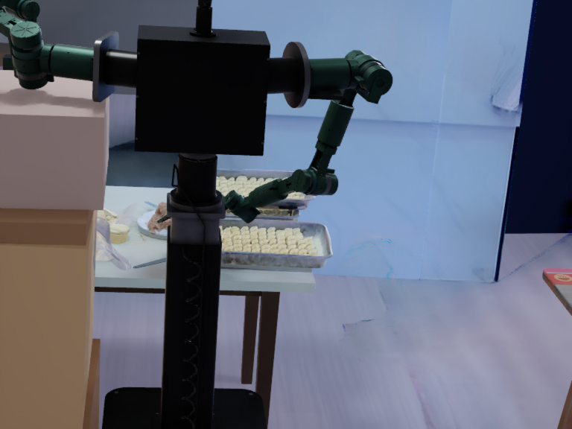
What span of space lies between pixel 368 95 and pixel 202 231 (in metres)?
0.546

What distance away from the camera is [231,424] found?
330.3cm

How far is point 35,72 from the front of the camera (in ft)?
9.465

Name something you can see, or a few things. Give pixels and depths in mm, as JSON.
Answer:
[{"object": "cardboard carton", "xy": [23, 223], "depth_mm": 2744}]

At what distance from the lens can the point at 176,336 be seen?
3.056 meters

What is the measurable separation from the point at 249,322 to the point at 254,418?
87.6cm

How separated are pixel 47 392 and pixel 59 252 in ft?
1.243

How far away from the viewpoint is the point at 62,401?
9.538ft

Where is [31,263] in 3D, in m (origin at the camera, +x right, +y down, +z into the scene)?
(-0.611, 0.117, 2.775)

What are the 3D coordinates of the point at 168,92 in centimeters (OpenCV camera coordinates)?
(-28.5, -29.6, 280.7)

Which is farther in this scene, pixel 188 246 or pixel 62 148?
pixel 188 246

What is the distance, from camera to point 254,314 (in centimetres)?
418.9

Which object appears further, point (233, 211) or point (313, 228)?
point (313, 228)

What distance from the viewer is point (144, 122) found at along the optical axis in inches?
111.35

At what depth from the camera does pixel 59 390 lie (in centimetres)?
289.6

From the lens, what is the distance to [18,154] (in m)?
2.778

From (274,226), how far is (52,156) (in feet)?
3.660

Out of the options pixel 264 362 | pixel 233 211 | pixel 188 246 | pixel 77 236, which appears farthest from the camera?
pixel 264 362
